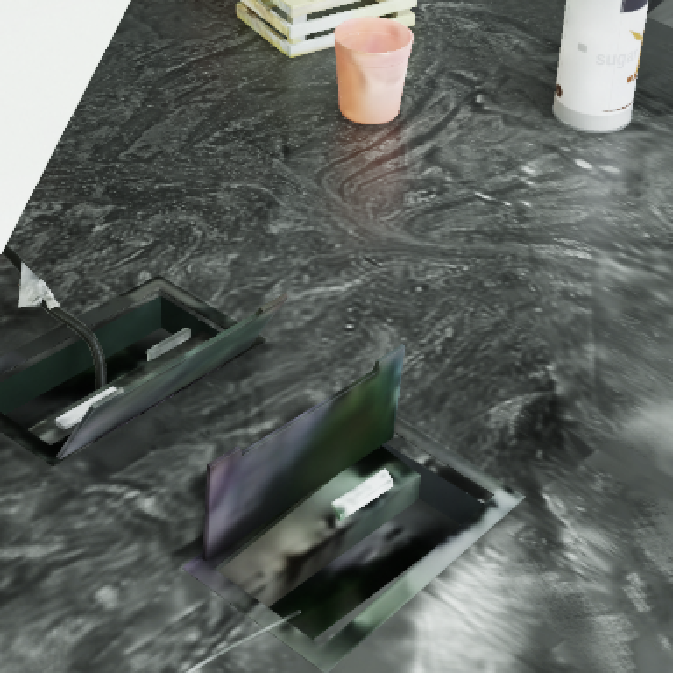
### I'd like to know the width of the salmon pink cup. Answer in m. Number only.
0.07

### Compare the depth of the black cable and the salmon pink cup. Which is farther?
salmon pink cup

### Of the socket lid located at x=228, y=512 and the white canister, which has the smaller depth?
socket lid

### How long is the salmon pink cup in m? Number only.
0.11

